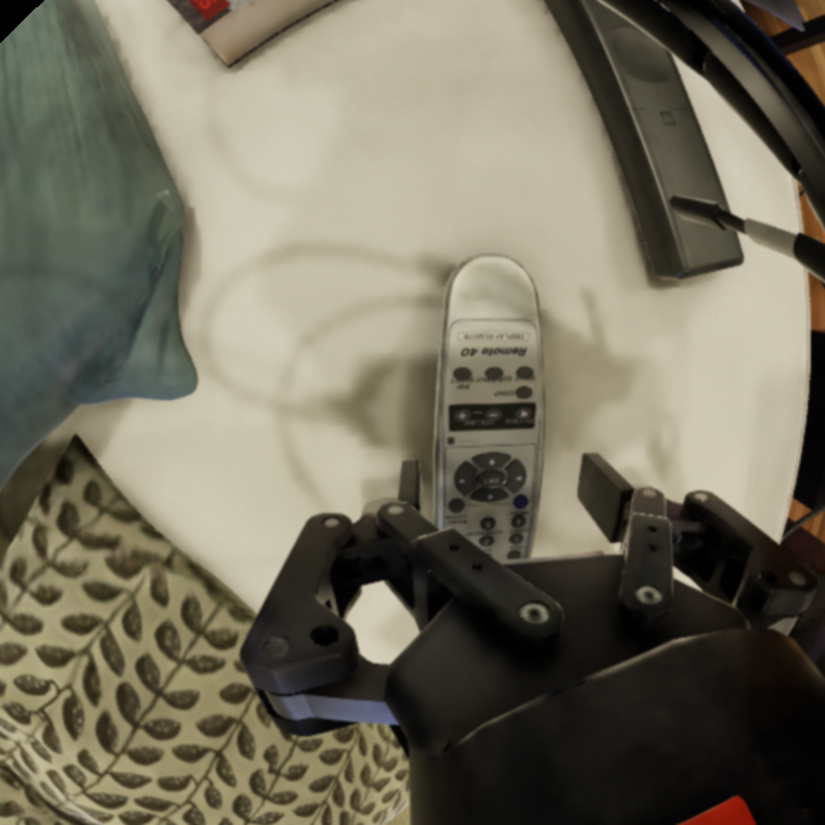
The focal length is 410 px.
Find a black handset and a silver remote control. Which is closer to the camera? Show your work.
Black handset: pixel (665, 143), depth ≈ 11.6 cm
Silver remote control: pixel (495, 393), depth ≈ 15.2 cm
Comparison: 11.6 < 15.2
Closer to the camera: black handset
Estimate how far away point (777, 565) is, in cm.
7.7
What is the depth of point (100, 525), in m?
0.155
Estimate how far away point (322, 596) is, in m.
0.088
